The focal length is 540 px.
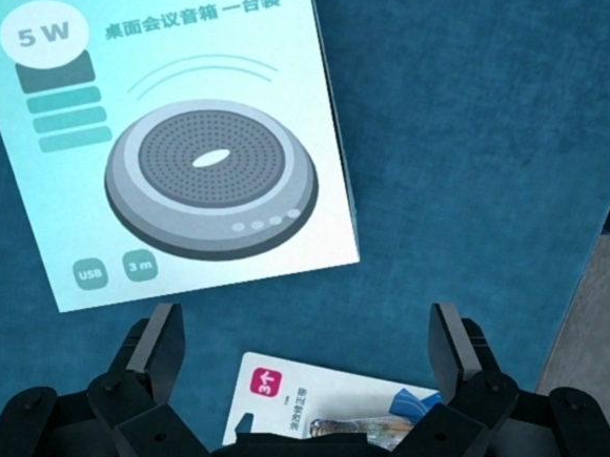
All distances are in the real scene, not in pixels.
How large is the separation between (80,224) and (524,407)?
226 mm

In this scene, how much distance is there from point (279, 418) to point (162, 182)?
0.22 metres

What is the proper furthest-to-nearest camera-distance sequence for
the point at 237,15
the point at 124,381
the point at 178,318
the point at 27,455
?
the point at 237,15
the point at 178,318
the point at 124,381
the point at 27,455

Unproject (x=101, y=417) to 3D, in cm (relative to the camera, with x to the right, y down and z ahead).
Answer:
(-5.0, 4.6, 13.5)

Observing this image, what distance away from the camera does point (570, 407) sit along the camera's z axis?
0.439 ft

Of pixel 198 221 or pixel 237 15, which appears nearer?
pixel 237 15

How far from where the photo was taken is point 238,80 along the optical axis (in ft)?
0.85

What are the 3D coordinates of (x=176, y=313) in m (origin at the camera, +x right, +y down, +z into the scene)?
(-0.042, 0.028, 0.180)

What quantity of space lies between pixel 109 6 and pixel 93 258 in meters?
0.12

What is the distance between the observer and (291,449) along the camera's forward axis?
4.91 inches

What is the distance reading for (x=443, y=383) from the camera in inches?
6.58

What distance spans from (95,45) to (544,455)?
0.24 metres

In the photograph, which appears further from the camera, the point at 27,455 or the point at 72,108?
the point at 72,108

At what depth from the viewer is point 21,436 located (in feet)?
0.42

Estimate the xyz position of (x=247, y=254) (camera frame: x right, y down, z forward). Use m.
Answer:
(-0.030, 0.014, 0.281)

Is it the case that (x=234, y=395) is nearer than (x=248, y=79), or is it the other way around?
(x=248, y=79)

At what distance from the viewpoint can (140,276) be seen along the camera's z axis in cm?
28.6

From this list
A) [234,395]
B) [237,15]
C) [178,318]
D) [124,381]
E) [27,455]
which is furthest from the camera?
[234,395]

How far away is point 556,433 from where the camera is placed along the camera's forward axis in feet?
0.42

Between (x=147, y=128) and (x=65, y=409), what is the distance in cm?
15.6

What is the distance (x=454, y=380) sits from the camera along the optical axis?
6.03 inches

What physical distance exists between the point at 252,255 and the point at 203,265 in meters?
0.03

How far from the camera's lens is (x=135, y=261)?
0.28 m
